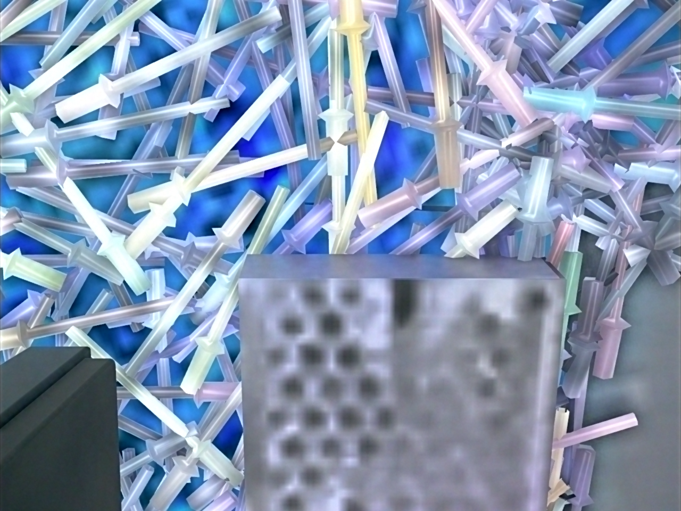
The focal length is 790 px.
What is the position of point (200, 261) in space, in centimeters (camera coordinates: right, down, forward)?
(-2.1, 0.1, 11.6)

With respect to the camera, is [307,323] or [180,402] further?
[180,402]

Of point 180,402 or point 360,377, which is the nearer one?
point 360,377

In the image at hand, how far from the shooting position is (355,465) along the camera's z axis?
108 millimetres

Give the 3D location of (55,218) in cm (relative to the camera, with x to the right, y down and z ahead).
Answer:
(-4.1, -0.5, 11.4)

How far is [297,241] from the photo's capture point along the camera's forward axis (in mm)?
113

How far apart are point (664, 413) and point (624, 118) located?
0.150 feet

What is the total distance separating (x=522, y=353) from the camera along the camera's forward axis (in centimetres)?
10.4

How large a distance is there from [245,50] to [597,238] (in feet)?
0.184

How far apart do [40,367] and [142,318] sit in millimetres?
42

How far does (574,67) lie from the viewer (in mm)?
103

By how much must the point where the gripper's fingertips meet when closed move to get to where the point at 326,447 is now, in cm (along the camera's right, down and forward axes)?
(-0.9, 0.2, 2.2)

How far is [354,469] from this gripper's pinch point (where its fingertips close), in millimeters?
24

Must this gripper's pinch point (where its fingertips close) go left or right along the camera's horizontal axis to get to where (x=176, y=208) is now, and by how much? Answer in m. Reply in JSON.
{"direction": "left", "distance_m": 0.031}

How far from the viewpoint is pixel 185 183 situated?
11.2 cm

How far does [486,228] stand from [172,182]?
0.146 feet

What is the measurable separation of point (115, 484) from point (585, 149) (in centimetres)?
7.2

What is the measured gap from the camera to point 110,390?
81mm

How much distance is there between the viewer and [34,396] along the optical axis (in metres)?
0.068

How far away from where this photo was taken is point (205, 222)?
120 millimetres

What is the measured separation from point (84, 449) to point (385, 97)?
0.196 ft

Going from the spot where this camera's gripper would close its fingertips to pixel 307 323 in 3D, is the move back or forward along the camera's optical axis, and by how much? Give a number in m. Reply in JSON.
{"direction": "forward", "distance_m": 0.017}

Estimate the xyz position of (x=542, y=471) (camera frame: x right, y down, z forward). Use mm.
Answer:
(28, 30, 109)

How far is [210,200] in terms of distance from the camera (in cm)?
12.0
